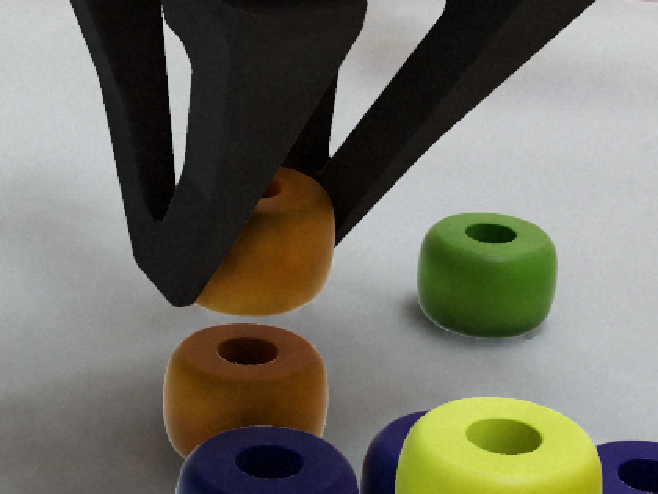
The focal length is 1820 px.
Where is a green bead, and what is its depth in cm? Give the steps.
Location: (469, 298)
Endpoints: (416, 275), (557, 275)
Size in pixels = 557 - 416 = 141 px
Actual size: about 2.8 cm
Depth = focal length * actual size / size in pixels = 1820 * 2.8 / 141 = 36.1 cm
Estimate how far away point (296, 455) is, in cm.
28.3
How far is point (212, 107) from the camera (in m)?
0.250
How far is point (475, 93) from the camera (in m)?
0.285
